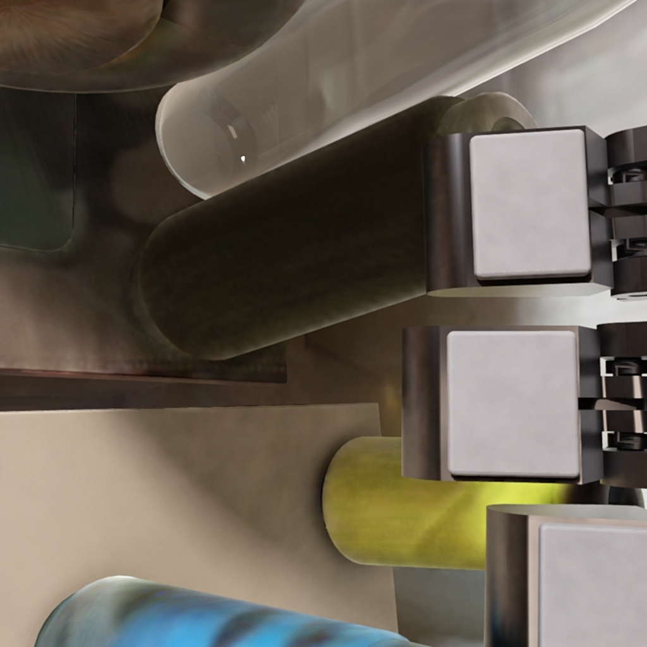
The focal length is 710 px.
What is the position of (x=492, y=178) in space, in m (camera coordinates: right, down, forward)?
(0.030, -0.026, 0.127)

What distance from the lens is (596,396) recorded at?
135mm

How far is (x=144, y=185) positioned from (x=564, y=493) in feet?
0.752

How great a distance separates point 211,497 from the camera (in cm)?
27.5

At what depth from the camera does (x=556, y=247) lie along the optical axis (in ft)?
0.410

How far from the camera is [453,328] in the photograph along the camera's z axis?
0.133 m

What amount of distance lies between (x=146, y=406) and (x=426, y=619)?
31.5 centimetres

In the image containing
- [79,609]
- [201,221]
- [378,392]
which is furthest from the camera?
[378,392]

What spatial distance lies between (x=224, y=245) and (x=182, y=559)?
0.116 metres

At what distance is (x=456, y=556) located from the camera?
26.2 cm

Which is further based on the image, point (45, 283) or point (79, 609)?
point (45, 283)

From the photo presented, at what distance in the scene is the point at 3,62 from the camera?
15.3 cm

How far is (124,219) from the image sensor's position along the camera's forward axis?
0.328 m

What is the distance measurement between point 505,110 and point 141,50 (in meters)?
0.101

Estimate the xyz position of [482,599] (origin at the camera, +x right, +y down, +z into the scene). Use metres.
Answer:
(0.076, 0.132, 0.341)

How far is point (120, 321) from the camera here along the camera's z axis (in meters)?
0.318

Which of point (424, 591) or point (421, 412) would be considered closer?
point (421, 412)
